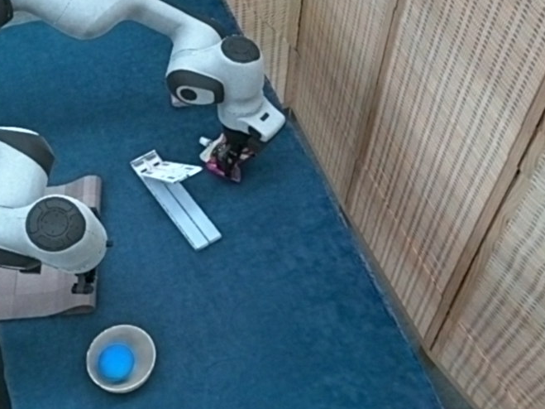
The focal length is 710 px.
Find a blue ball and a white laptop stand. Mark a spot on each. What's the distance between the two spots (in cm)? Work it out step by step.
Blue ball: at (122, 359), depth ≈ 121.8 cm
White laptop stand: at (172, 174), depth ≈ 139.1 cm
Gap across the image ≈ 32.0 cm
Depth gap = 139.1 − 121.8 = 17.3 cm
Distance = √(gap across the image² + depth gap²) = √(32.0² + 17.3²) = 36.4 cm
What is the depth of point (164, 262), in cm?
140.4
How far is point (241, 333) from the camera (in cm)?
131.8
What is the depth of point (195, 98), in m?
1.298
